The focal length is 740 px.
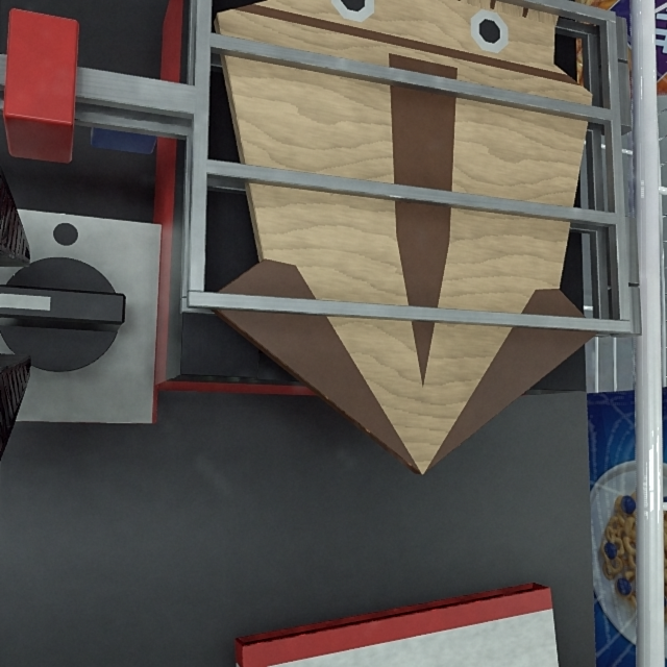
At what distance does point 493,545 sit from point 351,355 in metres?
0.164

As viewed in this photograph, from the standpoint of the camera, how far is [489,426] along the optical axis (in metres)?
0.337

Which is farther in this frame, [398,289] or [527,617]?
[527,617]

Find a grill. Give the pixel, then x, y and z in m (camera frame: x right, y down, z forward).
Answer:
[143, 114], at (-0.052, -0.060, 0.203)

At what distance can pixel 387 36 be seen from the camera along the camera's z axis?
0.742ft

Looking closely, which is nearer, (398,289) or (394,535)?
(398,289)

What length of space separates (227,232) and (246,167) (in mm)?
21

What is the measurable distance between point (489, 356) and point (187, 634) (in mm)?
159

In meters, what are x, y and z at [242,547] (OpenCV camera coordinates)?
(-0.036, 0.085, 0.292)

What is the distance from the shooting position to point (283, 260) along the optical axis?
0.206 m

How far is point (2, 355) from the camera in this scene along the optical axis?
193mm

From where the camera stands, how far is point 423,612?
303 mm

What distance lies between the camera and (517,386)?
0.228 metres

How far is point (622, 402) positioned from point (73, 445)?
1.498 feet

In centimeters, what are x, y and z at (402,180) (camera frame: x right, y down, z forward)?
(2.1, -4.6, 22.2)

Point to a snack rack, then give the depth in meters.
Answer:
(641, 49), 0.394 meters

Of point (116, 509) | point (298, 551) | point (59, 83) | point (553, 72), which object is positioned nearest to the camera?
point (59, 83)

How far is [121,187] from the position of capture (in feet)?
0.958

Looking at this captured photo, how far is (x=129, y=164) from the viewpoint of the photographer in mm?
294
